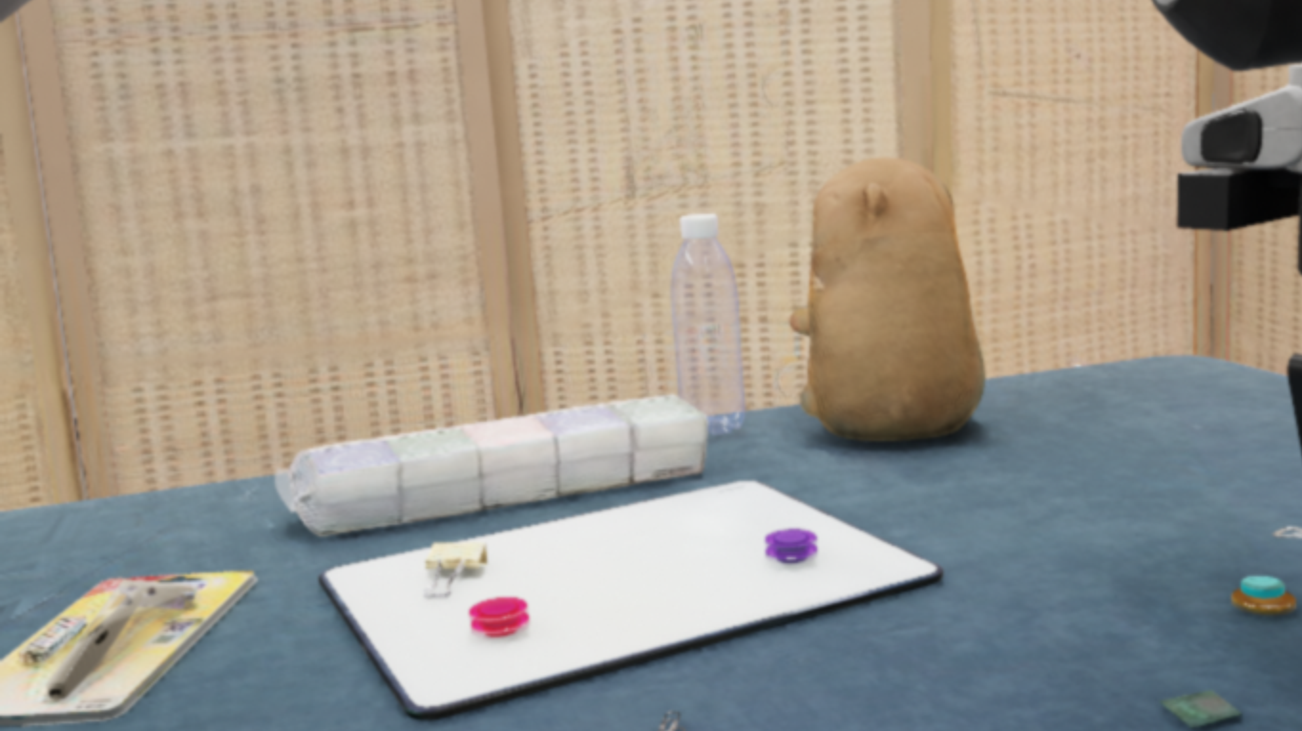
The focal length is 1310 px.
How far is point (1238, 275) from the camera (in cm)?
173.0
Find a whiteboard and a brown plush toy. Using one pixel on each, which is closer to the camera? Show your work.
Whiteboard: pixel (709, 543), depth ≈ 79.7 cm
Brown plush toy: pixel (861, 329), depth ≈ 96.6 cm
Depths: 79.7 < 96.6
Closer to the camera: whiteboard
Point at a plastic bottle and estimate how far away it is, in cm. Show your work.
Position in the image: (713, 292)
Edge pixels: (699, 238), (715, 434)
Size in the image = √((715 - 699)² + (434 - 238)²) = 197 px
Actual size ≈ 15.9 cm
Depth = focal length · actual size / size in the image = 1310 · 15.9 / 197 = 105.7 cm
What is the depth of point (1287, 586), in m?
0.694
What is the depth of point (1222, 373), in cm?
118.4
